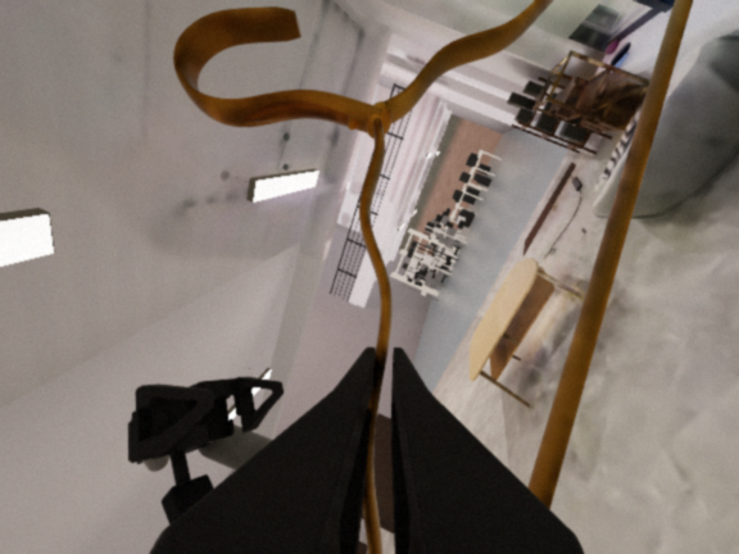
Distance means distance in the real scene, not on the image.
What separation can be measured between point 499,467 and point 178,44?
0.179m

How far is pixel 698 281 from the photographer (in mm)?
1205

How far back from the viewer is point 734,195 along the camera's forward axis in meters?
1.196

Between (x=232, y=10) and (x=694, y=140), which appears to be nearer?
(x=232, y=10)

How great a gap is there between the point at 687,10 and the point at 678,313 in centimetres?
164.7

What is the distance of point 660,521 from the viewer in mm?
990

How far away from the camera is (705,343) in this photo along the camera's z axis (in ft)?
3.529

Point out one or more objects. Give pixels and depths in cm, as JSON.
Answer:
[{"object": "gold clothes hanger", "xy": [220, 30], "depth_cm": 14.5}]

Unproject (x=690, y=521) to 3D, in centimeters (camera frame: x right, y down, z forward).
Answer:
(100.4, 76.1, 90.0)

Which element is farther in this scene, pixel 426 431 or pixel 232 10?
pixel 232 10

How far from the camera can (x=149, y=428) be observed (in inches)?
12.91

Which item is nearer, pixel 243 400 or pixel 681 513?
pixel 243 400

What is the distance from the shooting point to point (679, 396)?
1093 millimetres

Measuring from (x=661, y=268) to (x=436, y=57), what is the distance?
1.927m

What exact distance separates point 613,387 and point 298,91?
74.23 inches

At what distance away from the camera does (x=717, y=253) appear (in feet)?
3.833

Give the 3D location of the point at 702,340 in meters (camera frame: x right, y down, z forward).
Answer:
(1.264, 0.241, 1.089)

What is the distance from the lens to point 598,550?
3.854ft
